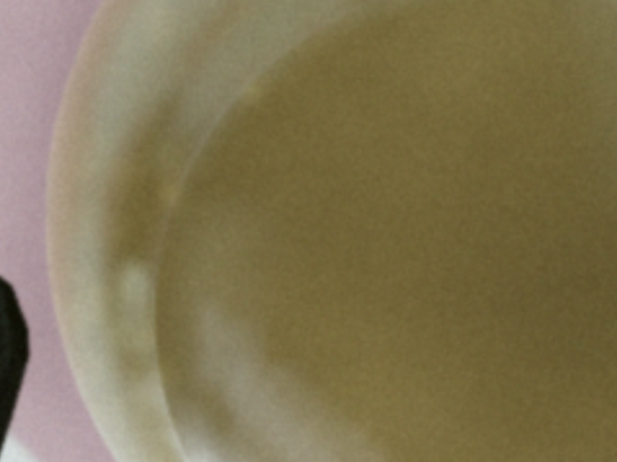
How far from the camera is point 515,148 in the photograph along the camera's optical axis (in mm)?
94

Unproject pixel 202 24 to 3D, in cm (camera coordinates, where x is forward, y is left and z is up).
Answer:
(10.4, 1.1, 2.1)

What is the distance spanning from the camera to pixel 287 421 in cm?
10.2

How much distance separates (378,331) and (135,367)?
0.025 meters

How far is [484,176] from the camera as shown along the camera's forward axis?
0.311ft

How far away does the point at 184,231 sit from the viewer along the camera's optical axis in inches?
3.88

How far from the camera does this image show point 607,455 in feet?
0.328

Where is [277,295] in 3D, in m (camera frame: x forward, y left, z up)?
(0.099, 0.003, -0.006)

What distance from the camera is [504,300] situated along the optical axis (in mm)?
97

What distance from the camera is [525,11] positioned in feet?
0.299

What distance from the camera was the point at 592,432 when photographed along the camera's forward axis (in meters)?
0.100

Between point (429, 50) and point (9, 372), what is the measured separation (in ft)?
0.162

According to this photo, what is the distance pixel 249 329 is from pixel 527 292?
0.026 m

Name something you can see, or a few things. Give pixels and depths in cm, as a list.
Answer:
- brown bowl (458,52): 9.3 cm
